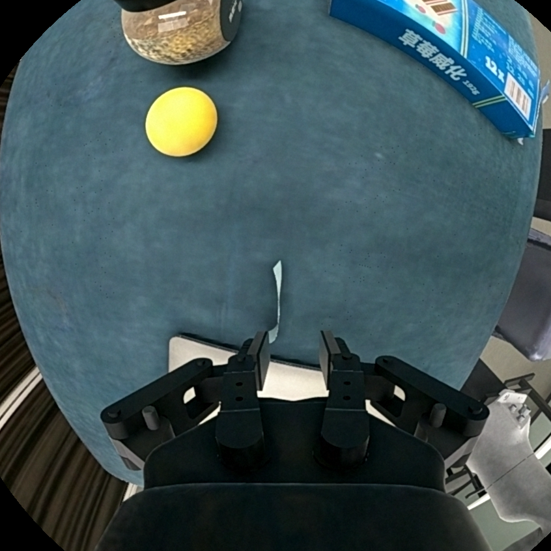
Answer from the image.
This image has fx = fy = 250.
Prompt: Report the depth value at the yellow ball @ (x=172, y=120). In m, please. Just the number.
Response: 0.119

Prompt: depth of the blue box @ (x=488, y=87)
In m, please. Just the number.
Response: 0.102

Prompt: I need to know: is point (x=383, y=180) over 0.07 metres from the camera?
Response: Yes.

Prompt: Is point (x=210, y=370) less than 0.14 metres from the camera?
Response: Yes.

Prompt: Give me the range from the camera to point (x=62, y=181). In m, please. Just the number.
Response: 0.173

